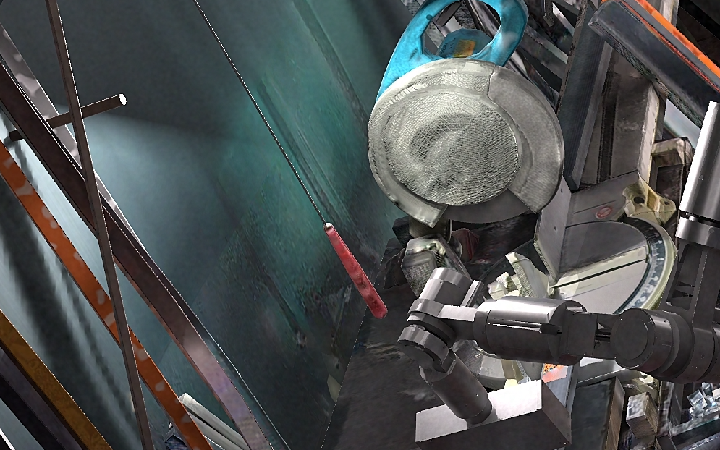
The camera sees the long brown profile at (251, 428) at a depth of 301 cm.
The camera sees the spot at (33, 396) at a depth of 296 cm.
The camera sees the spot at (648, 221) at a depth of 363 cm.
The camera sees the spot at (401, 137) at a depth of 346 cm.
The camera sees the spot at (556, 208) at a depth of 370 cm.
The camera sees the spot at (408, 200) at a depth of 353 cm.
